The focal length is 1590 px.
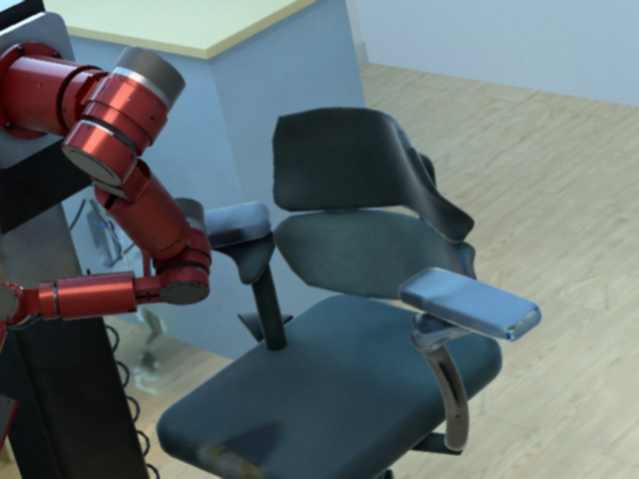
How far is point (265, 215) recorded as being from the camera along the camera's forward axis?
294.8 cm

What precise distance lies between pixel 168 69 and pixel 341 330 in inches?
38.23

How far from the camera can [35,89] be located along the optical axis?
87.38 inches

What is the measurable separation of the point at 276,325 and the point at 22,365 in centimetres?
56.4

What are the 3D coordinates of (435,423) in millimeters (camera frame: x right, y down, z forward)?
(201, 318, 2740)

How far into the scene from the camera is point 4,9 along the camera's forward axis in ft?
7.575

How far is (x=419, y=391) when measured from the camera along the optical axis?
2.762 metres

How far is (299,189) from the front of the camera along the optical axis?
9.566 feet

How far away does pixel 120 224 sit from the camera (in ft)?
7.345

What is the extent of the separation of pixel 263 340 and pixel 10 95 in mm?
922

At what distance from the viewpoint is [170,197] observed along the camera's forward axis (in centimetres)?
226.7

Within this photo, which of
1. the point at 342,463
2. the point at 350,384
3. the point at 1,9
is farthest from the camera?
the point at 350,384

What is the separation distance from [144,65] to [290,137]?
77.3 cm

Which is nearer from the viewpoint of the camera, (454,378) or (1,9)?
(1,9)

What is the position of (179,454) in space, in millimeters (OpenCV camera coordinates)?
(-247, 379, 2795)

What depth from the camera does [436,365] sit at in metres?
2.604

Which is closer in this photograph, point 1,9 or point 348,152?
point 1,9
